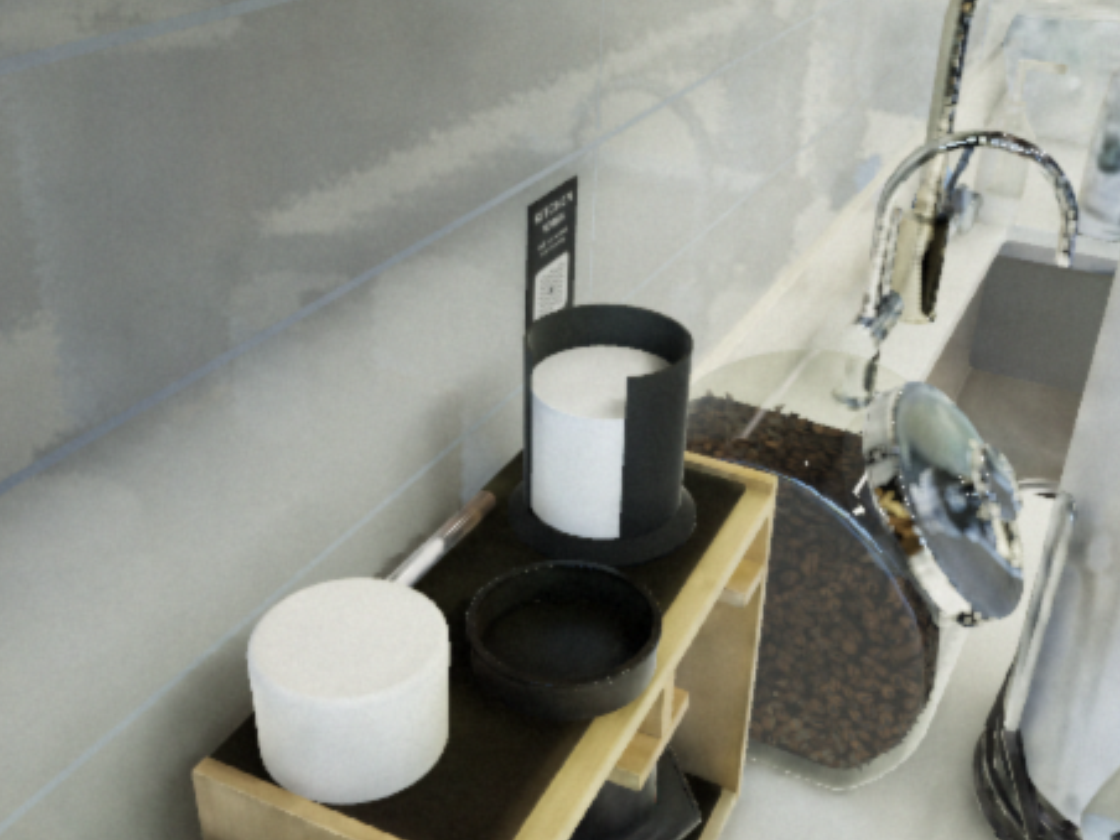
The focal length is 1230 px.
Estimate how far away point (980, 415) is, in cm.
139.8
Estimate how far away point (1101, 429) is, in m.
0.535
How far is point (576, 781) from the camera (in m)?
0.393
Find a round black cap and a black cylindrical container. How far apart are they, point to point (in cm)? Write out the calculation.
Round black cap: pixel (586, 638), depth ≈ 44.9 cm
Black cylindrical container: pixel (600, 422), depth ≈ 46.7 cm
Gap across the image ≈ 7.9 cm
Depth gap = 46.7 − 44.9 = 1.8 cm
Total distance = √(gap across the image² + depth gap²) = √(7.9² + 1.8²) = 8.1 cm
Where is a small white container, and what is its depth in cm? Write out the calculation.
Pixel: (353, 702)
Edges: (348, 577), (348, 802)
Size in the image = 802 − 577 = 225 px
True size ≈ 7.2 cm
Depth = focal length × true size / size in the image = 1230 × 7.2 / 225 = 39.4 cm
